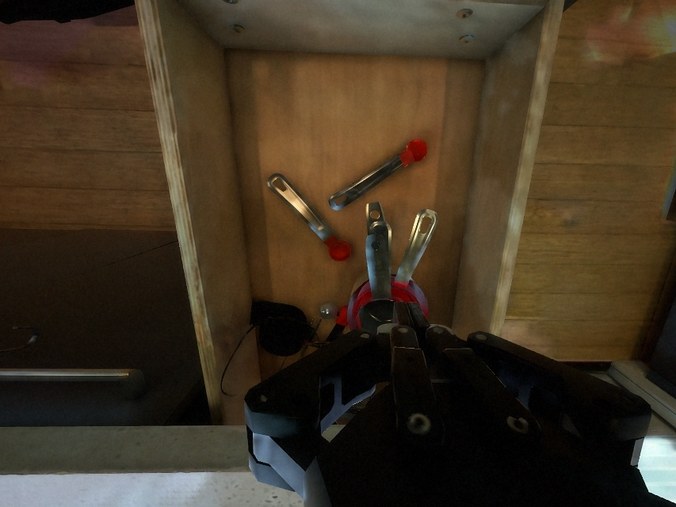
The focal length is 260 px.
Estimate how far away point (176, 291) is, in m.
0.472
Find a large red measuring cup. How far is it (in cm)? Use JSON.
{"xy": [415, 253], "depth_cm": 24.4}
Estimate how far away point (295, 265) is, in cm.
29.6
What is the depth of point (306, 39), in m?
0.217
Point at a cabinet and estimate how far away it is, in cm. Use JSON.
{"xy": [34, 258], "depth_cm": 62.3}
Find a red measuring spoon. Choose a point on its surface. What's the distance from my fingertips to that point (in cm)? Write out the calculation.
Where the fingertips would meet: at (405, 315), depth ~ 16.9 cm
Red measuring spoon: at (353, 190), depth ~ 26.7 cm
Ahead = object depth - fingertip depth = 26.7 - 16.9 = 9.8 cm
Right of the fingertips ~ -4.0 cm
Down from the fingertips ~ -10.4 cm
Total distance = sqrt(ahead**2 + right**2 + down**2) = sqrt(9.8**2 + (-4.0)**2 + (-10.4)**2) = 14.8 cm
